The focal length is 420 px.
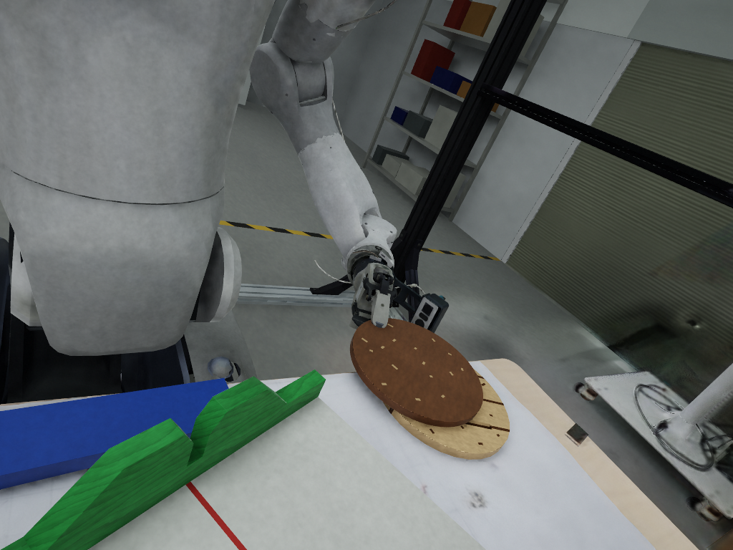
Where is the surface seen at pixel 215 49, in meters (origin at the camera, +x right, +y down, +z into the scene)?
(-0.136, -0.204, 0.384)

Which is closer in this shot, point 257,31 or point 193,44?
point 193,44

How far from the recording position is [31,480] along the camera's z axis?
266 mm

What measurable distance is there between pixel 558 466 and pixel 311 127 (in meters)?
0.588

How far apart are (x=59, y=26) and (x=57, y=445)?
1.012ft

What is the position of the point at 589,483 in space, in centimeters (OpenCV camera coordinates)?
(25.1, 23.4, 47.7)

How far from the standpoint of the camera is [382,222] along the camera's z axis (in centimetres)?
74.5

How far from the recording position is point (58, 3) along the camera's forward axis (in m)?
0.316

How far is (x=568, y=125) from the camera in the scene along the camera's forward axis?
49.69 inches

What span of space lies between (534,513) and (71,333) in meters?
0.502

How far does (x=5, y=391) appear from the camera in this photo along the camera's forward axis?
0.698 meters

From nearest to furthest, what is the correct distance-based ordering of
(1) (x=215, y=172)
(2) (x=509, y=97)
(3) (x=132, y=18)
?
(3) (x=132, y=18) < (1) (x=215, y=172) < (2) (x=509, y=97)

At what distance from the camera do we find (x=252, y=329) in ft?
4.899

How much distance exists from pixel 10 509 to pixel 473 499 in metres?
0.349

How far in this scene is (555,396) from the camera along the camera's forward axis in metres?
1.901

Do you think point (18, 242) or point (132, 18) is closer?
point (132, 18)

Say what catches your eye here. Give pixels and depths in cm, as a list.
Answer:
- light tan slab [482,443]: 44.7 cm
- dark brown disc [432,395]: 46.6 cm

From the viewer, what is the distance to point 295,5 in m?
0.564
